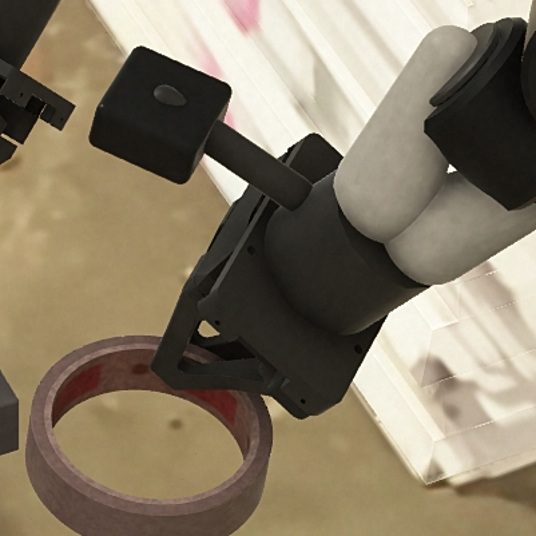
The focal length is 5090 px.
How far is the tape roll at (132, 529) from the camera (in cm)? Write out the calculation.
Real size ≈ 9.7 cm
Opposite edges: (37, 387), (252, 512)
Size in pixels = sqrt((252 - 37)^2 + (512 - 387)^2) = 249 px
Distance = focal length * real size / size in pixels = 5090 * 9.7 / 249 = 198.3 cm
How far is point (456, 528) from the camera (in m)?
3.22
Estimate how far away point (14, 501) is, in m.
3.24
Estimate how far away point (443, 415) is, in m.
3.21
